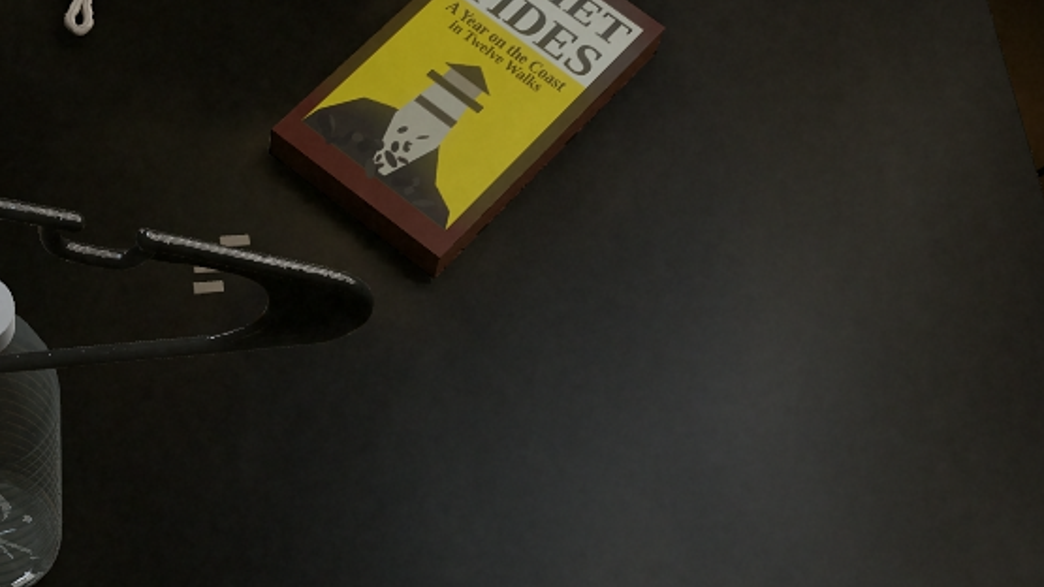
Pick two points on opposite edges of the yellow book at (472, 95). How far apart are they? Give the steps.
Physical size: about 10.7 cm
Opposite edges: (393, 18), (545, 167)
Apparent size = sqrt((545 - 393)^2 + (167 - 18)^2) = 213 px
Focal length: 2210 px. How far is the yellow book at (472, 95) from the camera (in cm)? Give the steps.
Depth = focal length * physical size / apparent size = 2210 * 10.7 / 213 = 111.0 cm
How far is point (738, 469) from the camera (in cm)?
102.5
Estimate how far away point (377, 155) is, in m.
1.059
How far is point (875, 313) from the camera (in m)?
1.079
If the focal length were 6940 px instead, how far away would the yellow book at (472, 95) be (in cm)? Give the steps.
Depth = focal length * physical size / apparent size = 6940 * 10.7 / 213 = 348.6 cm
